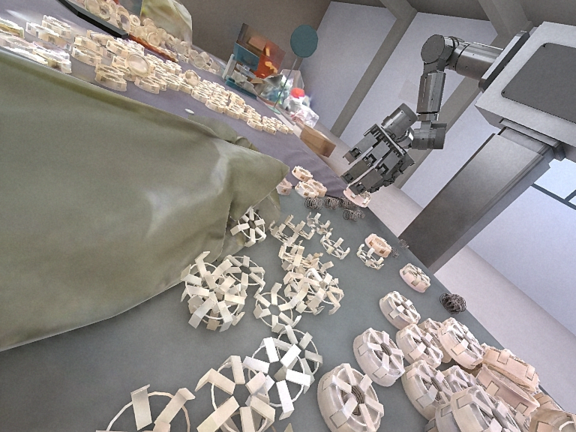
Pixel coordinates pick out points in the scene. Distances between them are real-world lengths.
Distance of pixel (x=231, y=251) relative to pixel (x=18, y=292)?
226 millimeters
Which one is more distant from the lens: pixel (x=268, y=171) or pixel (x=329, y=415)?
pixel (x=268, y=171)
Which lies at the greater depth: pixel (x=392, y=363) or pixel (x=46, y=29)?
pixel (x=46, y=29)
